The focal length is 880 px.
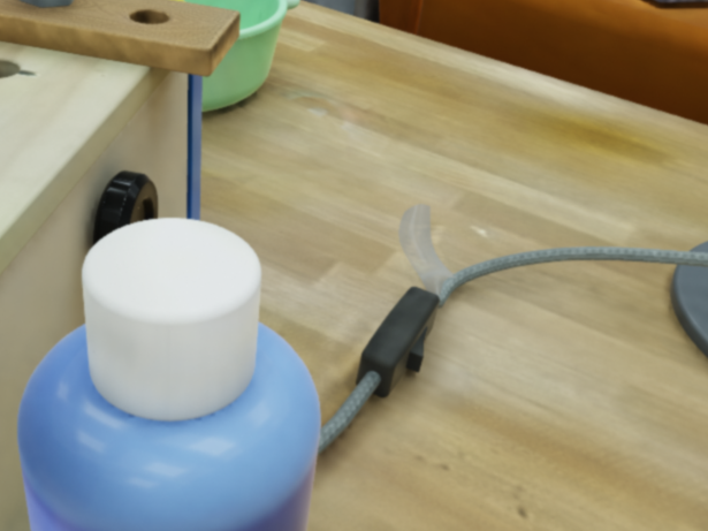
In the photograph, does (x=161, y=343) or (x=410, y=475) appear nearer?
(x=161, y=343)

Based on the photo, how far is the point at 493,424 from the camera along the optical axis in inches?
13.53

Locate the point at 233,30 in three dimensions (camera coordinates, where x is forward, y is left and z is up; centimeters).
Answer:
(30.6, 4.2, 8.2)

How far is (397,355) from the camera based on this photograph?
34.1 centimetres

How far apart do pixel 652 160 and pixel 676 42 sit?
1572mm

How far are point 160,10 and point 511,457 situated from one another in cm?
20.6

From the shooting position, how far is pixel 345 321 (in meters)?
0.385

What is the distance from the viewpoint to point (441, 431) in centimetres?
33.7

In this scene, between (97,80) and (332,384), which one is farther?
(332,384)

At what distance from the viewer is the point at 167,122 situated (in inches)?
12.68

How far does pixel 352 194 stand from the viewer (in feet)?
1.565

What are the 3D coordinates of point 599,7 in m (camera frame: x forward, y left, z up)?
(2.050, -0.568, 0.597)

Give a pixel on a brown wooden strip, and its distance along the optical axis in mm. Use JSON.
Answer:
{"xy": [103, 36], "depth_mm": 283}

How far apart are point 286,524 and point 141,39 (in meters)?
0.190

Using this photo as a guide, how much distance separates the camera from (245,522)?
133 millimetres

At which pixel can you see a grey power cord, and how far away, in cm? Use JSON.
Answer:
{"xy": [391, 344], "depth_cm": 34.5}

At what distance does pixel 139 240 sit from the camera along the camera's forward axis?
134mm

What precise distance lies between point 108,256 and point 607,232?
38.8 cm
